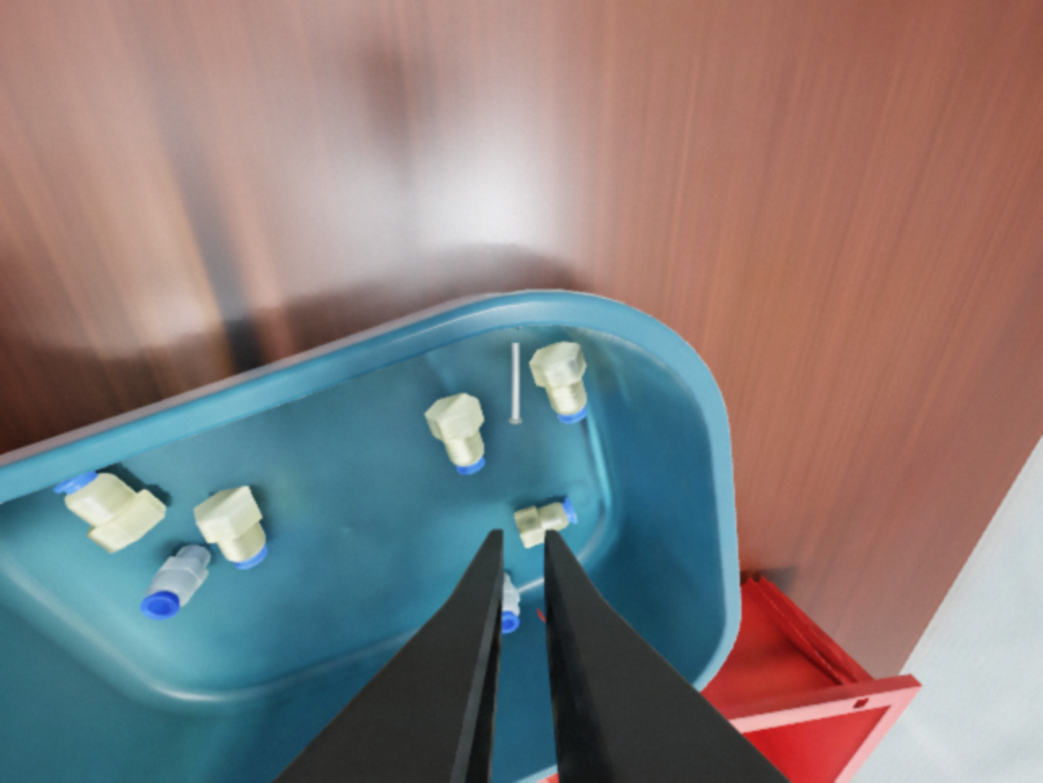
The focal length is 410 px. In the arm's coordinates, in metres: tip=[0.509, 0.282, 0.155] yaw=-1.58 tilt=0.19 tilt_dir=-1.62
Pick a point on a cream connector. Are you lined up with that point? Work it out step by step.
Cream connector: pixel (448, 424)
Where the gripper would land: (493, 435)
Gap right in the picture ≈ -0.016 m
Gap up in the picture ≈ 0.015 m
Picture right, in the arm's axes = (cos(yaw), sin(yaw)) = (cos(-1.58), sin(-1.58)) = (-0.009, -1.000)
Picture up, in the arm's axes = (-sin(yaw), cos(yaw)) = (1.000, -0.009)
Move = gap right · picture right + gap up · picture up = -0.016 · (-0.009, -1.000) + 0.015 · (1.000, -0.009) = (0.015, 0.016) m
Target = tip + move = (0.509, 0.282) + (0.015, 0.016) = (0.524, 0.298) m
Length of the move = √(0.015² + 0.016²) = 0.022 m
Lined up (within 0.02 m)? 0.022 ≥ 0.02, so no
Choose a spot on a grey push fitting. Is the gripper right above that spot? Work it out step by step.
Grey push fitting: pixel (173, 583)
Where the gripper would land: (493, 435)
Gap right in the picture ≈ -0.110 m
Gap up in the picture ≈ -0.034 m
Picture right, in the arm's axes = (cos(yaw), sin(yaw)) = (cos(-1.58), sin(-1.58)) = (-0.009, -1.000)
Picture up, in the arm's axes = (-sin(yaw), cos(yaw)) = (1.000, -0.009)
Move = gap right · picture right + gap up · picture up = -0.110 · (-0.009, -1.000) + (-0.034) · (1.000, -0.009) = (-0.033, 0.110) m
Target = tip + move = (0.509, 0.282) + (-0.033, 0.110) = (0.476, 0.392) m
Length of the move = √((-0.033)² + 0.110²) = 0.115 m
Lined up (within 0.02 m)? 0.115 ≥ 0.02, so no
